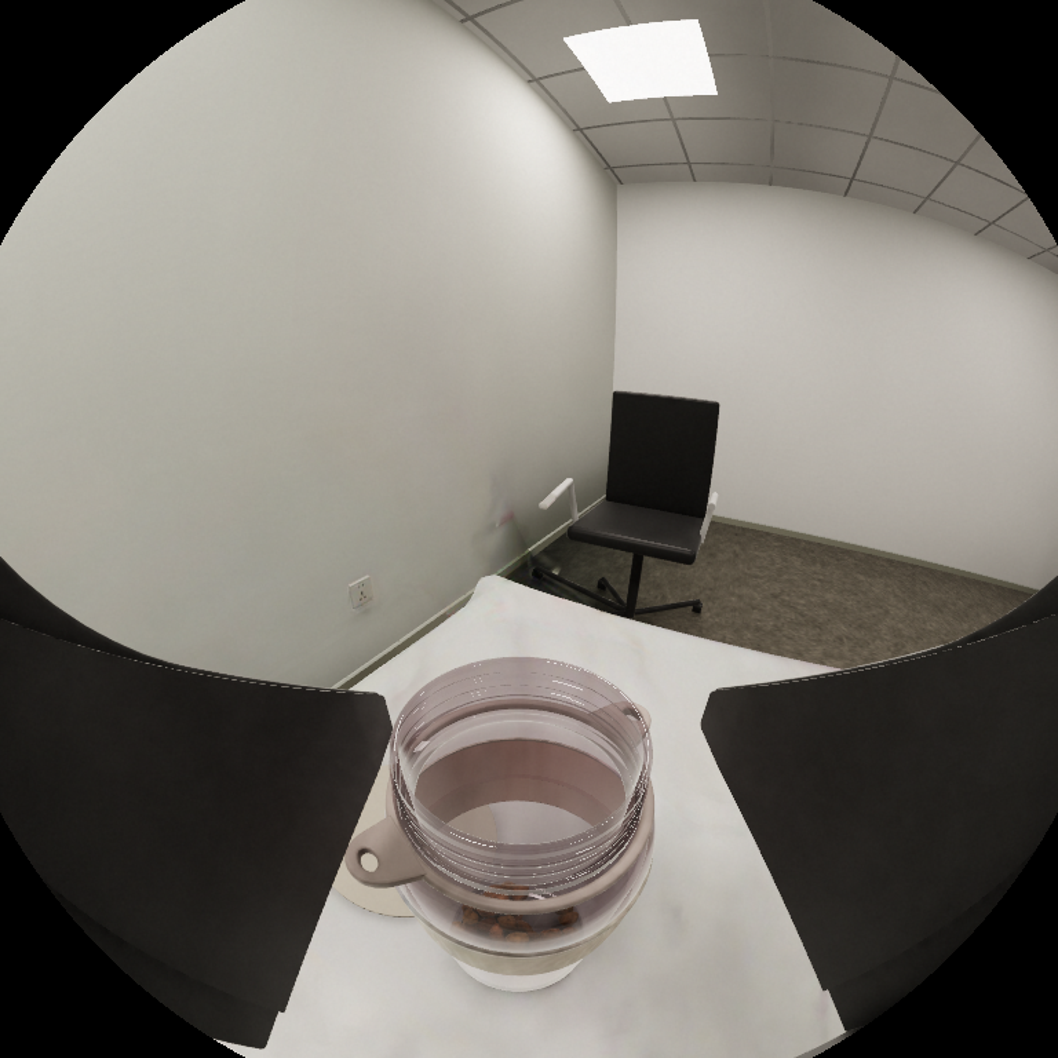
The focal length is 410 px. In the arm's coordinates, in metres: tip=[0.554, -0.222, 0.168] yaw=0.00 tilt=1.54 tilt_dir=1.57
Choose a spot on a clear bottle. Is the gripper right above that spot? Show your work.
Clear bottle: at (524, 818)
Going straight down, the gripper lands at: (529, 924)
Gap right in the picture ≈ -0.004 m
Gap up in the picture ≈ 0.035 m
Picture right, in the arm's axes = (cos(yaw), sin(yaw)) = (cos(0.00), sin(0.00)) = (1.000, 0.000)
Picture up, in the arm's axes = (-sin(yaw), cos(yaw)) = (0.000, 1.000)
Move = gap right × picture right + gap up × picture up = -0.004 × (1.000, 0.000) + 0.035 × (0.000, 1.000) = (-0.004, 0.035) m
Goal = tip + move = (0.554, -0.222) + (-0.004, 0.035) = (0.550, -0.187) m
Length of the move = √((-0.004)² + 0.035²) = 0.035 m
Lined up (within 0.02 m)? 0.035 ≥ 0.02, so no
